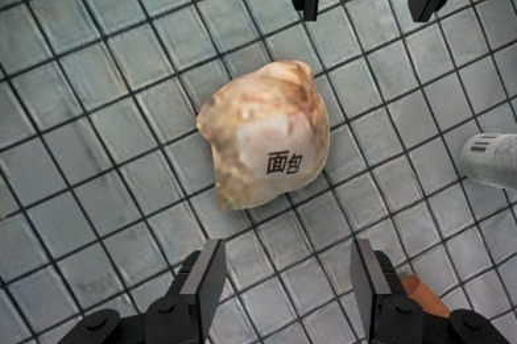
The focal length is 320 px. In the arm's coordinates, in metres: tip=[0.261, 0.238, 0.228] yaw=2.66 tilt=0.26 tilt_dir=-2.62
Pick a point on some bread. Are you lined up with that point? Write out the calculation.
Bread: pixel (251, 165)
Spot straight below the gripper: (270, 197)
Gap right in the image ≈ -0.017 m
Gap up in the image ≈ 0.032 m
Image right, in the arm's axes = (cos(yaw), sin(yaw)) = (cos(2.66), sin(2.66)) = (-0.886, 0.463)
Image up, in the arm's axes = (-sin(yaw), cos(yaw)) = (-0.463, -0.886)
Move = gap right * image right + gap up * image up = -0.017 * (-0.886, 0.463) + 0.032 * (-0.463, -0.886) = (0.000, -0.036) m
New position = tip + move = (0.261, 0.238) + (0.000, -0.036) = (0.261, 0.202) m
Length of the move = sqrt(0.000^2 + (-0.036)^2) = 0.036 m
Lined up (within 0.02 m)? 0.036 >= 0.02, so no
